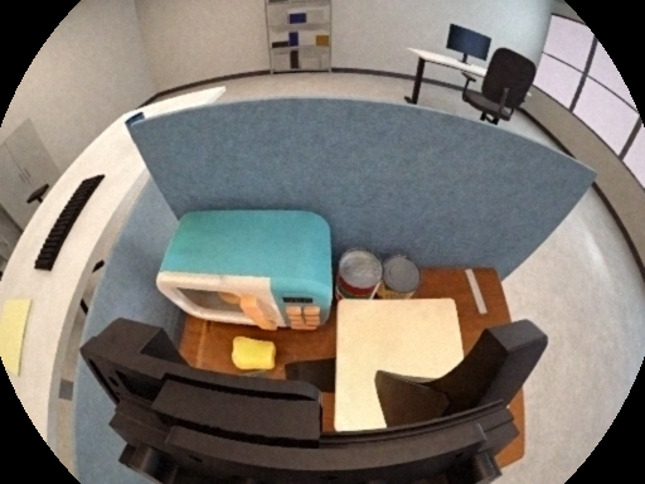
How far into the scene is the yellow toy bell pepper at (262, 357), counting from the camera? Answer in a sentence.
The yellow toy bell pepper at (262, 357) has a depth from the camera of 10.9 in.
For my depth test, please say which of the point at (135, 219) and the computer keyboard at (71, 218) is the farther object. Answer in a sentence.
Comparing the point at (135, 219) with the computer keyboard at (71, 218), the object at greater depth is the computer keyboard at (71, 218).
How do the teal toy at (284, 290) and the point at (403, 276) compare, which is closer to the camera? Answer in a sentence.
Comparing the teal toy at (284, 290) with the point at (403, 276), the nearer to the camera is the teal toy at (284, 290).
